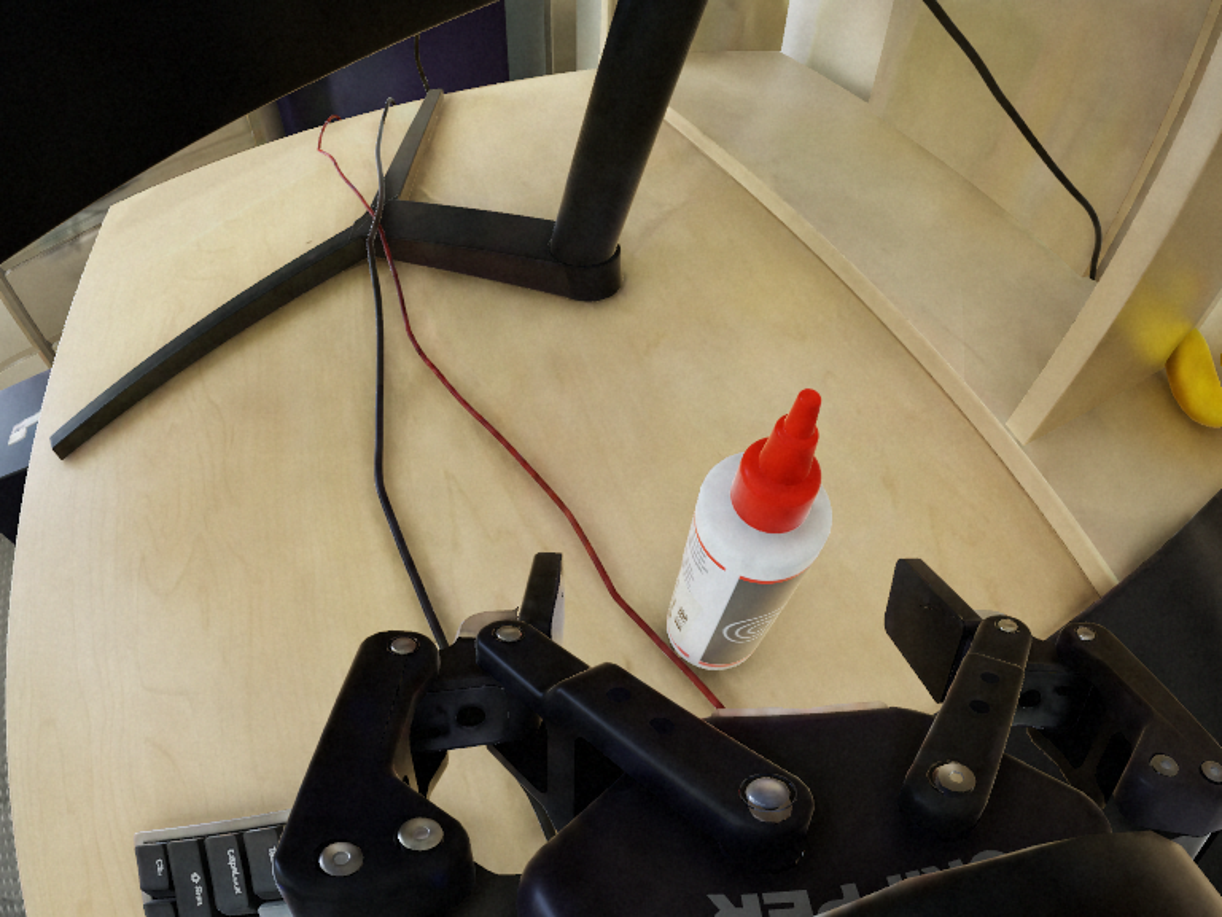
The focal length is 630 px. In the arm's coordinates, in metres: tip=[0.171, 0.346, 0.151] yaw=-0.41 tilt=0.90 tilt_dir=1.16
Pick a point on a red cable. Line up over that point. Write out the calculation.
Red cable: at (678, 659)
Spot straight below the gripper: (681, 676)
Gap right in the image ≈ -0.002 m
Gap up in the image ≈ 0.006 m
Image right, in the arm's axes = (cos(yaw), sin(yaw)) = (cos(-0.41), sin(-0.41)) = (0.917, -0.399)
Image up, in the arm's axes = (-sin(yaw), cos(yaw)) = (0.399, 0.917)
Move = gap right * image right + gap up * image up = -0.002 * (0.917, -0.399) + 0.006 * (0.399, 0.917) = (0.001, 0.006) m
Target = tip + move = (0.171, 0.346) + (0.001, 0.006) = (0.172, 0.352) m
Distance to move = sqrt(0.001^2 + 0.006^2) = 0.006 m
Lined up before the move (within 0.02 m)? 0.006 < 0.02, so yes
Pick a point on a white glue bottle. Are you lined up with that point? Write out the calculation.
White glue bottle: at (716, 602)
Spot straight below the gripper: (681, 676)
Gap right in the image ≈ 0.002 m
Gap up in the image ≈ 0.004 m
Image right, in the arm's axes = (cos(yaw), sin(yaw)) = (cos(-0.41), sin(-0.41)) = (0.917, -0.399)
Image up, in the arm's axes = (-sin(yaw), cos(yaw)) = (0.399, 0.917)
Move = gap right * image right + gap up * image up = 0.002 * (0.917, -0.399) + 0.004 * (0.399, 0.917) = (0.003, 0.003) m
Target = tip + move = (0.171, 0.346) + (0.003, 0.003) = (0.174, 0.349) m
Distance to move = sqrt(0.003^2 + 0.003^2) = 0.004 m
Lined up (within 0.02 m)? 0.004 < 0.02, so yes
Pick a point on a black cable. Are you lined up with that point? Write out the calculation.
Black cable: at (439, 639)
Spot straight below the gripper: (681, 676)
Gap right in the image ≈ -0.102 m
Gap up in the image ≈ 0.010 m
Image right, in the arm's axes = (cos(yaw), sin(yaw)) = (cos(-0.41), sin(-0.41)) = (0.917, -0.399)
Image up, in the arm's axes = (-sin(yaw), cos(yaw)) = (0.399, 0.917)
Move = gap right * image right + gap up * image up = -0.102 * (0.917, -0.399) + 0.010 * (0.399, 0.917) = (-0.090, 0.050) m
Target = tip + move = (0.171, 0.346) + (-0.090, 0.050) = (0.081, 0.396) m
Distance to move = sqrt((-0.090)^2 + 0.050^2) = 0.103 m
Lined up (within 0.02 m)? 0.103 >= 0.02, so no
